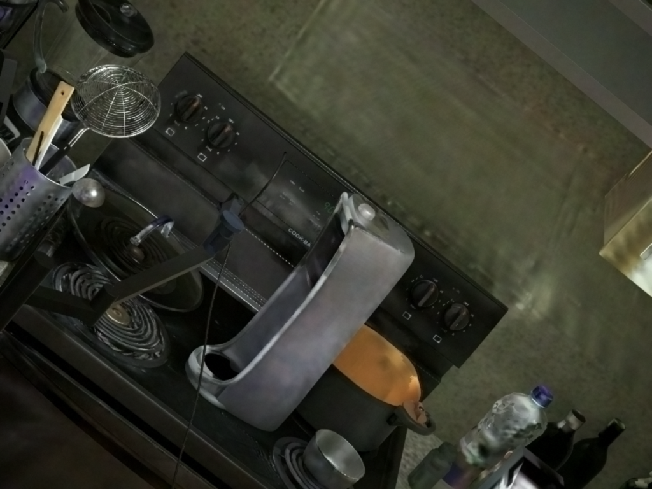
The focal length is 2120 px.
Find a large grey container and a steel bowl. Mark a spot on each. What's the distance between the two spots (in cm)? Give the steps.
Large grey container: at (374, 256), depth: about 343.3 cm
Steel bowl: at (332, 470), depth: about 353.0 cm
Gap in the image plane: about 36.3 cm
Depth gap = 353.0 - 343.3 = 9.7 cm
Distance = sqrt(gap in the image plane^2 + depth gap^2) = sqrt(36.3^2 + 9.7^2) = 37.6 cm
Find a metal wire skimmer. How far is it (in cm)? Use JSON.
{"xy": [98, 68], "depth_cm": 361.9}
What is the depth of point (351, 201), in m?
3.455
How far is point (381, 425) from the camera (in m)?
3.693
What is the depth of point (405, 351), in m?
3.958
